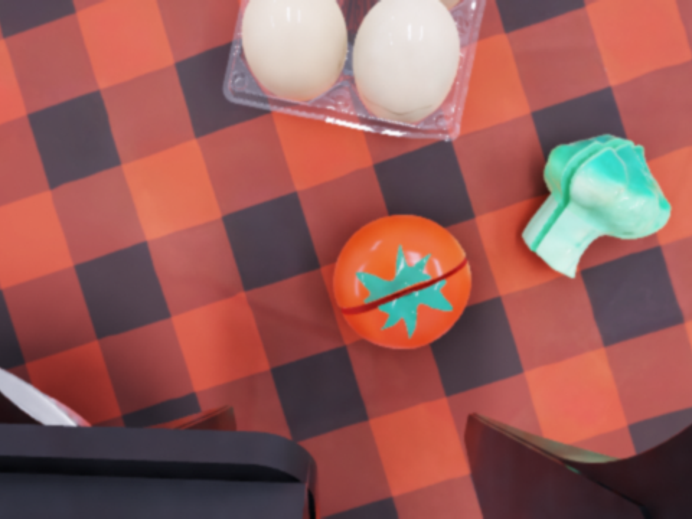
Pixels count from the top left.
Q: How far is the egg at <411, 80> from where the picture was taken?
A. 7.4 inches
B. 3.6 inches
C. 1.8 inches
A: A.
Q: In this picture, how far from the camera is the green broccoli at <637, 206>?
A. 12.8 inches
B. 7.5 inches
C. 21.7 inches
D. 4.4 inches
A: B.
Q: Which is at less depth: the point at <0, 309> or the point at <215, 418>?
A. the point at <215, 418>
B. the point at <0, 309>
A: A.
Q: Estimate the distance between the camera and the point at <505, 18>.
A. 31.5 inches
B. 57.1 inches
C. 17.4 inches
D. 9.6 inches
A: D.
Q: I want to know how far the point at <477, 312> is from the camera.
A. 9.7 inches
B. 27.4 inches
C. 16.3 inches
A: A.
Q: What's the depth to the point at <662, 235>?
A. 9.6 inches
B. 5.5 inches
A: A.
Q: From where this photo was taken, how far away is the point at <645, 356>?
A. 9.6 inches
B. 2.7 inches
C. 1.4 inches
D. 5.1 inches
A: A.
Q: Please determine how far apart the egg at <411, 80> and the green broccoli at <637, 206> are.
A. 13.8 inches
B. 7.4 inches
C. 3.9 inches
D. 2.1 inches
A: C.
